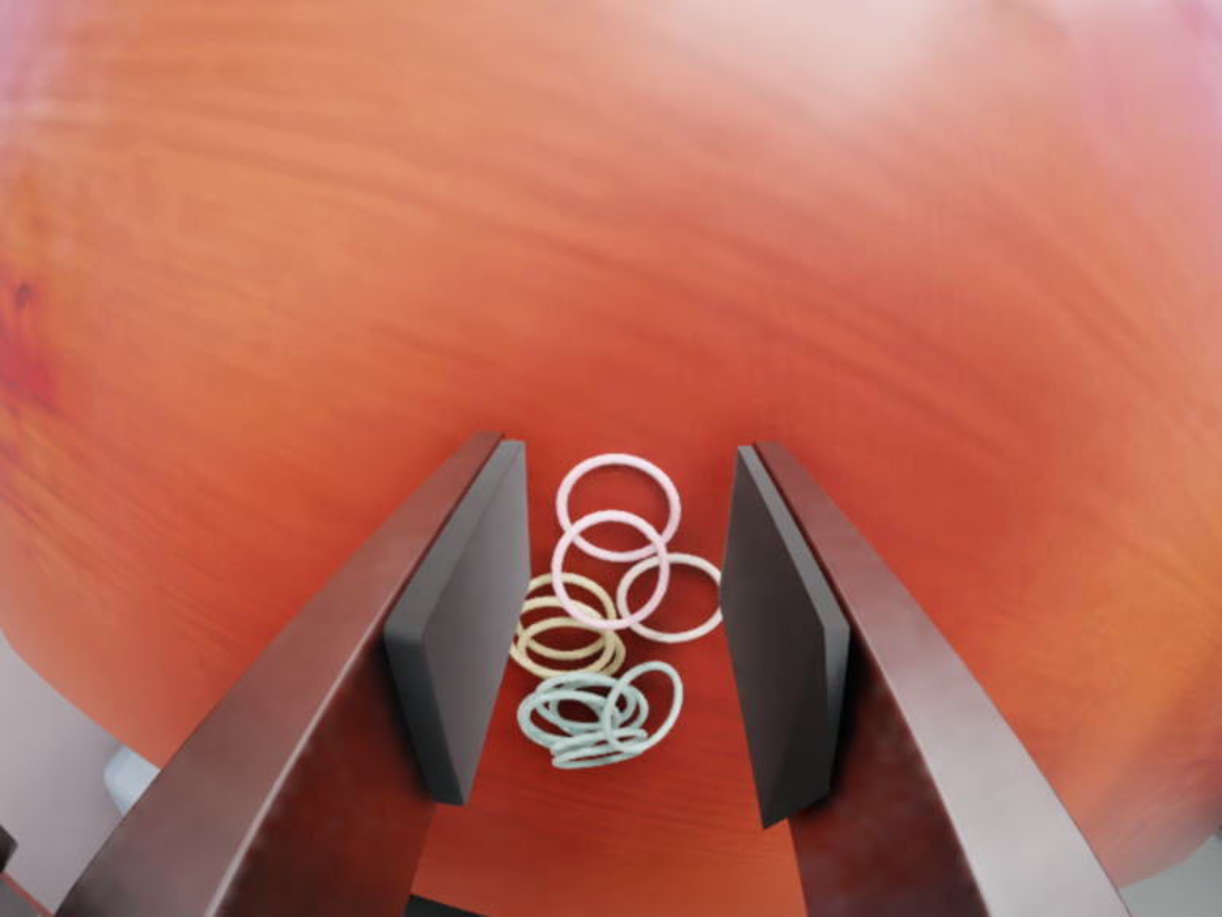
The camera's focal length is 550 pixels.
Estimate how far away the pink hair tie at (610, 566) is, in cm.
9.7
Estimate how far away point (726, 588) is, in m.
0.073
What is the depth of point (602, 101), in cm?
6.9
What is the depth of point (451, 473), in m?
0.059
